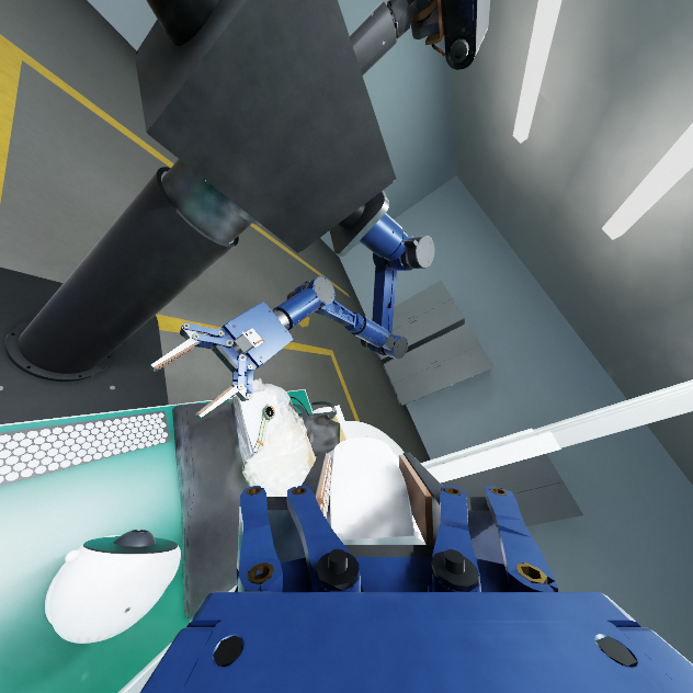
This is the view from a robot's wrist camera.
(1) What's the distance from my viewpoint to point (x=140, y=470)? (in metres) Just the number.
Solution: 0.406
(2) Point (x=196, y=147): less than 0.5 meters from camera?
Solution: yes
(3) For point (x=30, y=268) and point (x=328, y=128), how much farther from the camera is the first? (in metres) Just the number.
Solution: 0.641
